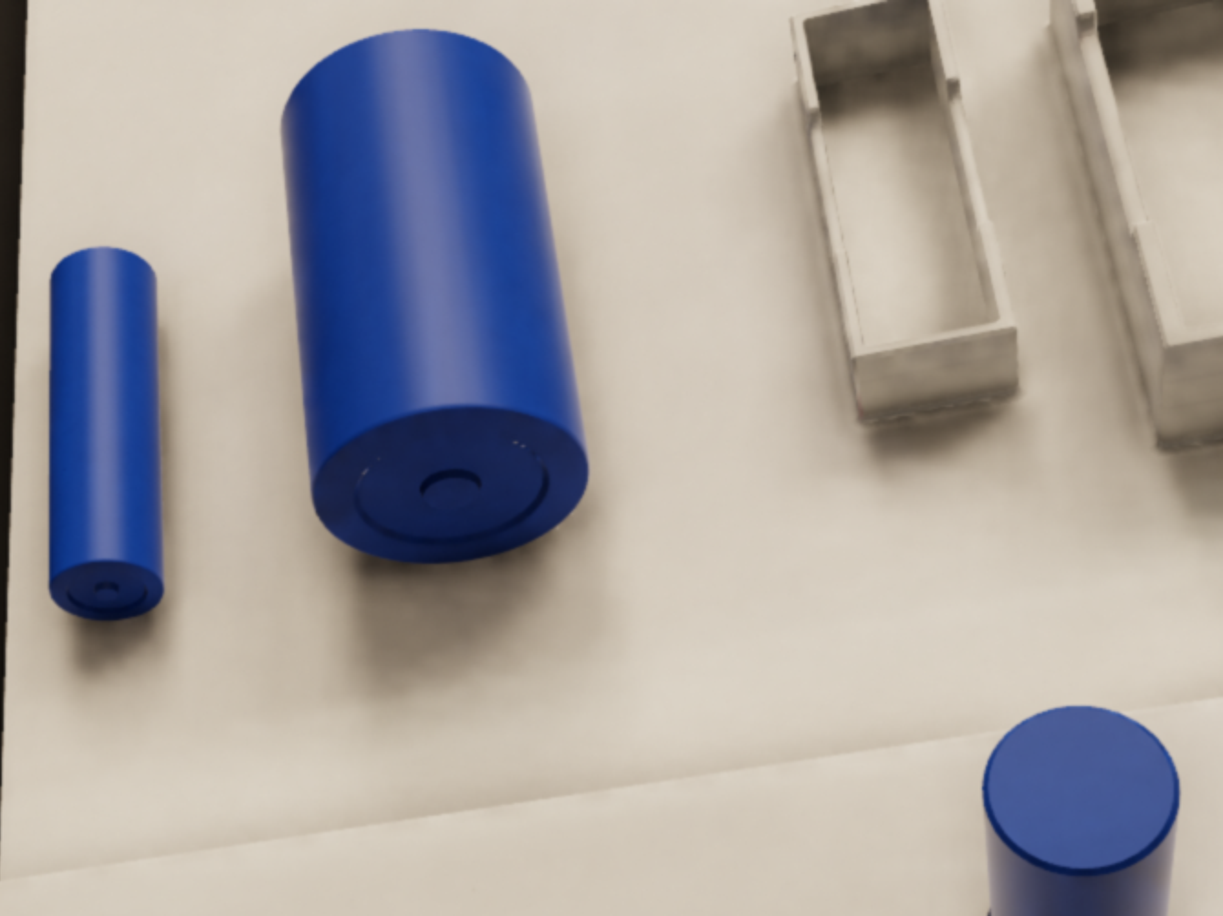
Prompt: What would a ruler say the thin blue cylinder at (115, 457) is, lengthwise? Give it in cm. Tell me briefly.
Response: Around 5.1 centimetres long.

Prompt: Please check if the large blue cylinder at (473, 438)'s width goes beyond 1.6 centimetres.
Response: yes

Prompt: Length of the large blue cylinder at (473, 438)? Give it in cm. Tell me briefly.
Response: Looks like 6.6 centimetres.

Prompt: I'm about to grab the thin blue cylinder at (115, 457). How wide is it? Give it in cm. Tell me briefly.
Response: My estimate is 1.4 centimetres.

